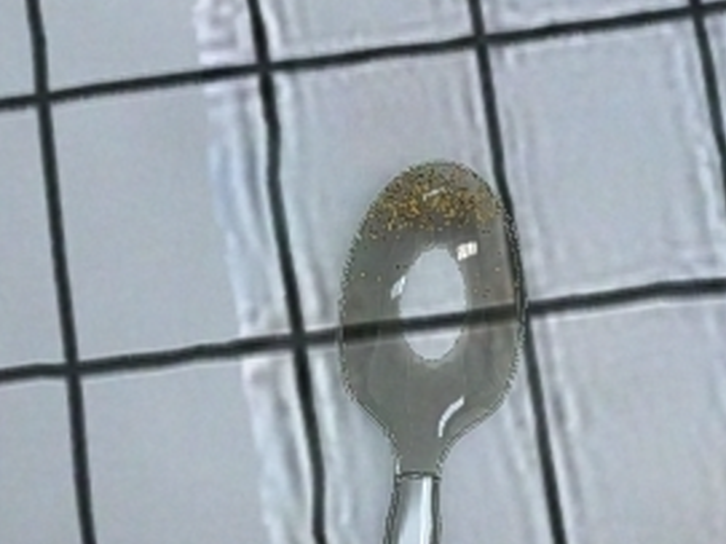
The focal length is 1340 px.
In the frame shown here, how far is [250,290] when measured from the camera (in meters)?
0.23

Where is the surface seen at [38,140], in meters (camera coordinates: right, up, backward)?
(-0.056, 0.022, -0.231)

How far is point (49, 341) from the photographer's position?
0.22m

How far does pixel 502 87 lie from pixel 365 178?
0.093 ft

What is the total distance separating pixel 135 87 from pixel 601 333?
0.295 ft

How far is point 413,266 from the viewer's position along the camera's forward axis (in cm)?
22.5

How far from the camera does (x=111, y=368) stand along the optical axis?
223 mm

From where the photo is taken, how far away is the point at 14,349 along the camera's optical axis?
0.734 feet

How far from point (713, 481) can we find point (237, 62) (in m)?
0.11

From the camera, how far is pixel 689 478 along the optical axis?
218 millimetres

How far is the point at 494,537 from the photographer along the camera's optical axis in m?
0.22

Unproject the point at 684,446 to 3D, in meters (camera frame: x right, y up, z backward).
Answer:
(0.053, -0.029, -0.219)

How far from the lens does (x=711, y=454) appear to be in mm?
218
